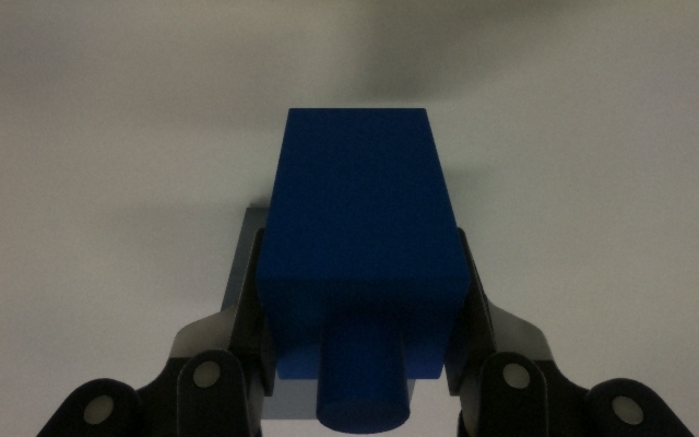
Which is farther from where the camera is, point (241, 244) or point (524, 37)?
point (241, 244)

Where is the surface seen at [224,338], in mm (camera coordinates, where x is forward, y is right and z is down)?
(93, -27, 26)

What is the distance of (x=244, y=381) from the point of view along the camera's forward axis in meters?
0.082

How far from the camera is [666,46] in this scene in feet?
0.580

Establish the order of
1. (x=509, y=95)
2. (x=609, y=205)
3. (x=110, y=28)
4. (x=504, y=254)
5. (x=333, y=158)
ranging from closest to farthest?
(x=333, y=158)
(x=110, y=28)
(x=509, y=95)
(x=609, y=205)
(x=504, y=254)

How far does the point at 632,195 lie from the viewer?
9.18 inches

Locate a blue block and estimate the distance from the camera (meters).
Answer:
(362, 250), 0.092 meters

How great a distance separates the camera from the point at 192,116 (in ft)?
0.652

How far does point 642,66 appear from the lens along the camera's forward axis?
183mm

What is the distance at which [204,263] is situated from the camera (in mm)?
272

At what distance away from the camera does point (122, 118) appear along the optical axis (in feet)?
0.654

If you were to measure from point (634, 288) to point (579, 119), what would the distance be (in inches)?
6.22

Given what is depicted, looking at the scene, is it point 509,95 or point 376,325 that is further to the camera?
point 509,95

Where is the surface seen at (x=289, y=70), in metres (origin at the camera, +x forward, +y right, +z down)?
(0.183, -0.026, -0.064)

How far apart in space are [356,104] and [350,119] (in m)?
0.067

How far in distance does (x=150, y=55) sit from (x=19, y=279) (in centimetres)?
20.3

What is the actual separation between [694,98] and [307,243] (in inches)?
7.97

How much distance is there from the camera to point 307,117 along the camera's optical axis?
133 millimetres
